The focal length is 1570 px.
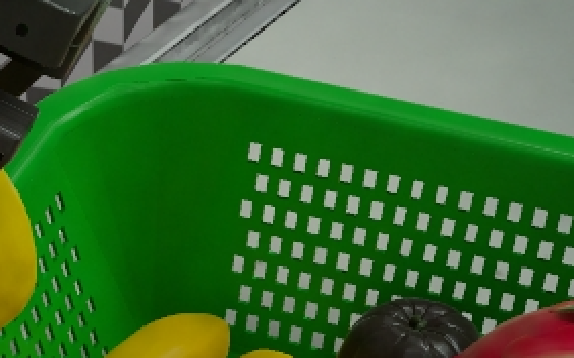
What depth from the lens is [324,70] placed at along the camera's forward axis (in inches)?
27.95

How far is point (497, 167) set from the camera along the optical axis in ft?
1.625

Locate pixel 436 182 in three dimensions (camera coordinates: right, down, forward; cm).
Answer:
(4.7, 0.1, 50.2)

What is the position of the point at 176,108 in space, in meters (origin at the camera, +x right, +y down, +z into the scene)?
(-0.036, -0.023, 0.512)

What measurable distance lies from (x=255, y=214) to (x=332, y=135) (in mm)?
40

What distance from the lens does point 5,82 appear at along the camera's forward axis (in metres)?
0.397

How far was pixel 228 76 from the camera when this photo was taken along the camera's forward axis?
51.3 cm

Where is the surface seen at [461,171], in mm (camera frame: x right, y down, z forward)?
(54, -2, 499)

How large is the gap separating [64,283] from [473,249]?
0.430 feet

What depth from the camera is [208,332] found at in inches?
19.91

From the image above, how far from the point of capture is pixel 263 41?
2.382 feet

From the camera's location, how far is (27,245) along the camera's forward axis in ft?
1.238

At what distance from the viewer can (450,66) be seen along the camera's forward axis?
71.9 centimetres

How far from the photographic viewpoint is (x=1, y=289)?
368 mm
